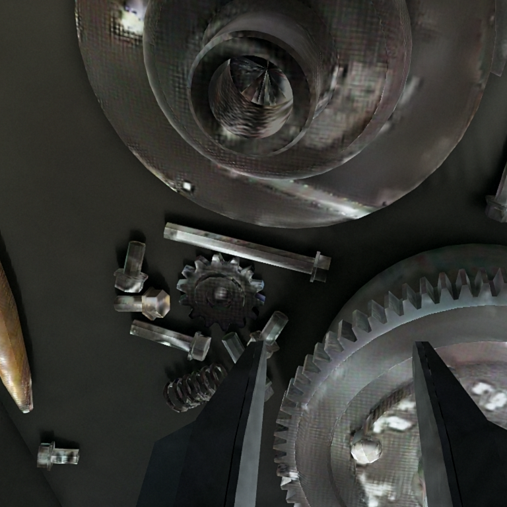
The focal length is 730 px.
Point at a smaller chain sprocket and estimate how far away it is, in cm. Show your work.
Location: (232, 295)
Endpoints: (177, 283), (264, 300)
Size in pixels = √((264 − 177)² + (300 − 283)²) = 89 px
Real size ≈ 2.8 cm
Distance from the camera = focal length × real size ÷ size in pixels = 730 × 2.8 ÷ 89 = 23.0 cm
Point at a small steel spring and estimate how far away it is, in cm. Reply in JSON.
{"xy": [198, 393], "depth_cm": 24.0}
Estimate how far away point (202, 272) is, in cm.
22.7
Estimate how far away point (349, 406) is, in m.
0.207
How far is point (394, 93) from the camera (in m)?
0.172
